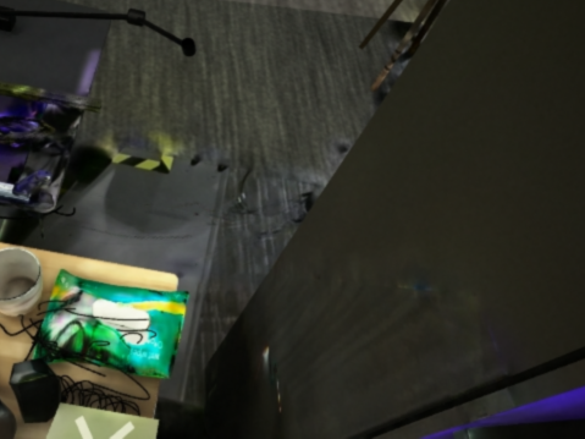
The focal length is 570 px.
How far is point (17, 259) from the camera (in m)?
0.987
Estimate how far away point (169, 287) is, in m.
1.104
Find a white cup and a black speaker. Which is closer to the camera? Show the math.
White cup: pixel (17, 291), depth ≈ 103.0 cm
Black speaker: pixel (38, 400), depth ≈ 86.6 cm
Comparison: 86.6 < 103.0
Closer to the camera: black speaker
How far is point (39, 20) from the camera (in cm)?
157.2
